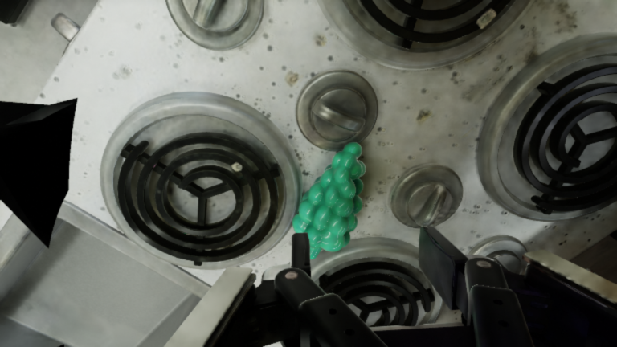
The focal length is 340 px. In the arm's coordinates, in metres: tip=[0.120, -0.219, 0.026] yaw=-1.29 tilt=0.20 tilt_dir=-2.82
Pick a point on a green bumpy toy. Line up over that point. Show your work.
Green bumpy toy: pixel (339, 185)
Going straight down, the gripper lands at: (347, 195)
Offset right in the picture ≈ -0.005 m
Offset up in the picture ≈ 0.006 m
Picture right, in the arm's axes = (cos(yaw), sin(yaw)) = (cos(-1.29), sin(-1.29)) = (0.277, -0.961)
Picture up, in the arm's axes = (-sin(yaw), cos(yaw)) = (0.961, 0.277)
Move = offset right × picture right + offset up × picture up = -0.005 × (0.277, -0.961) + 0.006 × (0.961, 0.277) = (0.004, 0.006) m
Target = tip + move = (0.120, -0.219) + (0.004, 0.006) = (0.124, -0.213) m
Length of the move = √(0.004² + 0.006²) = 0.007 m
Lined up already (within 0.02 m)? 0.007 < 0.02, so yes
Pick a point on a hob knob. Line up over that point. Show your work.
Hob knob: pixel (430, 204)
Going straight down, the gripper lands at: (347, 195)
Offset right in the picture ≈ 0.061 m
Offset up in the picture ≈ -0.019 m
Picture right, in the arm's axes = (cos(yaw), sin(yaw)) = (cos(-1.29), sin(-1.29)) = (0.277, -0.961)
Picture up, in the arm's axes = (-sin(yaw), cos(yaw)) = (0.961, 0.277)
Move = offset right × picture right + offset up × picture up = 0.061 × (0.277, -0.961) + (-0.019) × (0.961, 0.277) = (-0.001, -0.064) m
Target = tip + move = (0.120, -0.219) + (-0.001, -0.064) = (0.119, -0.283) m
Length of the move = √((-0.001)² + (-0.064)²) = 0.064 m
Lined up already (within 0.02 m)? 0.064 ≥ 0.02, so no
